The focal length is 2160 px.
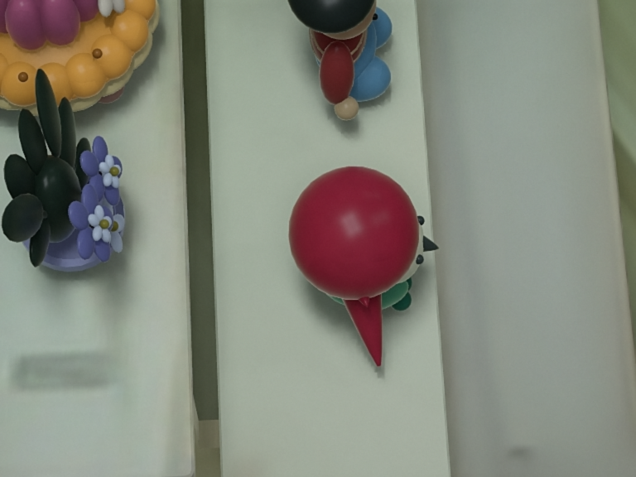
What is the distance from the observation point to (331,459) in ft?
1.936

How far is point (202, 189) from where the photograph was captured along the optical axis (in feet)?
2.407

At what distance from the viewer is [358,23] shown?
58.4cm

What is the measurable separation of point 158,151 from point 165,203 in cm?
1.5

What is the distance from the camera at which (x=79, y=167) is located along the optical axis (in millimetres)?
531

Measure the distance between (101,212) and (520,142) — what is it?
0.695 ft

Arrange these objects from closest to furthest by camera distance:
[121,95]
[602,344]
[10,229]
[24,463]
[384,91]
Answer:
[10,229]
[24,463]
[121,95]
[384,91]
[602,344]

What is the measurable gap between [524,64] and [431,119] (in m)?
0.036

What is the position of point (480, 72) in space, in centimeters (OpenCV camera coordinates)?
(5.2, -5.3, 69.4)

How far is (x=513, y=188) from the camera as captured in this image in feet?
2.231

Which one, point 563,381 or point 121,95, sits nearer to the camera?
point 121,95

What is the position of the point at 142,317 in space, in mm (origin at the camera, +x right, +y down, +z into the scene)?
(-44, 20, 543)

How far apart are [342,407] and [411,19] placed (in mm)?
120

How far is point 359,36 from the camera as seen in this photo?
0.602 m

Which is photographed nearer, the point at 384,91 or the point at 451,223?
the point at 384,91

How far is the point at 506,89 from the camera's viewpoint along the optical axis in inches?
27.23

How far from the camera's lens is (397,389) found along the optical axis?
1.958ft

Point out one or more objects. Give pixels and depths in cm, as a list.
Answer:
- boy figurine [340,56]: 59.6 cm
- red headed figurine [363,249]: 55.9 cm
